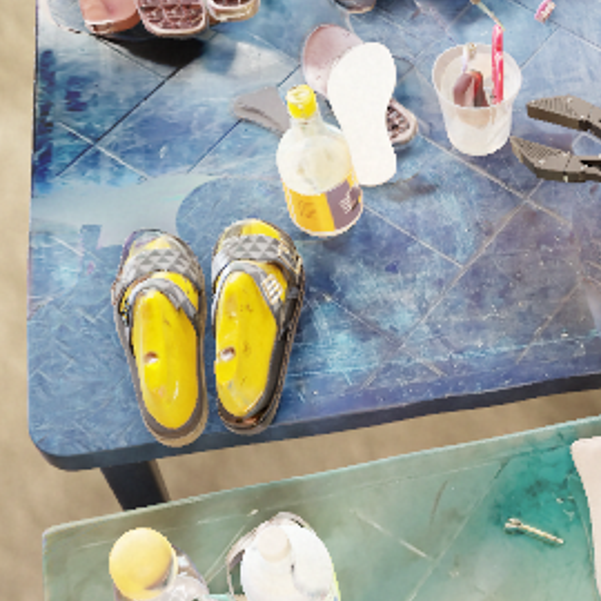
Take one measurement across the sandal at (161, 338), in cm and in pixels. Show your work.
Actual size ≈ 10.7 cm
Opposite edges: (120, 339), (204, 337)
Size in pixels = √((204 − 120)² + (339 − 337)²) = 84 px
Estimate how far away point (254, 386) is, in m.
1.83
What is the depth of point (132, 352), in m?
1.89
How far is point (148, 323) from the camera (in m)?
1.82
